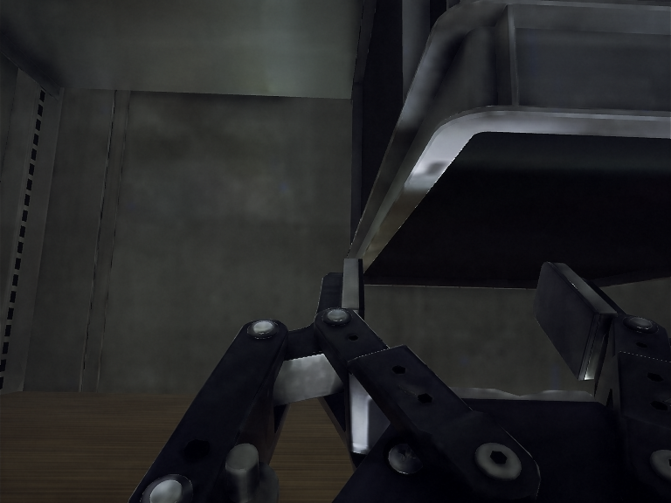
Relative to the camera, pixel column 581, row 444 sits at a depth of 8.1 cm.
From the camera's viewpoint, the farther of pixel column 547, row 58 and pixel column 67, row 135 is pixel column 67, row 135.
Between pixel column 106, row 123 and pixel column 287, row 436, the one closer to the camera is pixel column 287, row 436.
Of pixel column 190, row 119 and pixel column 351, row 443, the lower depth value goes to pixel column 351, row 443.
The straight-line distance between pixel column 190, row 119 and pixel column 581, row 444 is 82.9 cm.
